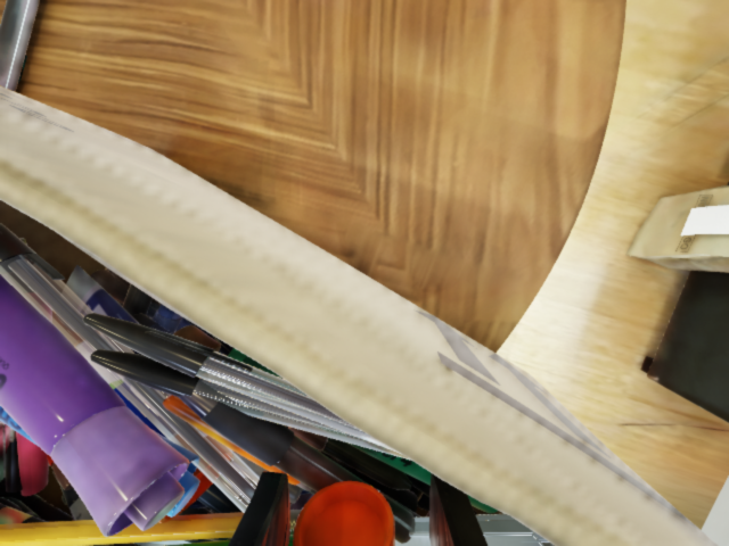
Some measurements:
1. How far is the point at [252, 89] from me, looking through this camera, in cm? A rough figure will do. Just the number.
14
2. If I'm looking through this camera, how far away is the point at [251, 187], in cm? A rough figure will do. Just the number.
14
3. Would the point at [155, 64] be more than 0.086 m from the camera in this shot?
Yes.
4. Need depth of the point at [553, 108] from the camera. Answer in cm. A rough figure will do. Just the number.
12
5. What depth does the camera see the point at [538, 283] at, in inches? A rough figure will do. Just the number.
5
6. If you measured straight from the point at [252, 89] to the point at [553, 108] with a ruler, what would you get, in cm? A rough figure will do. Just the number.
14
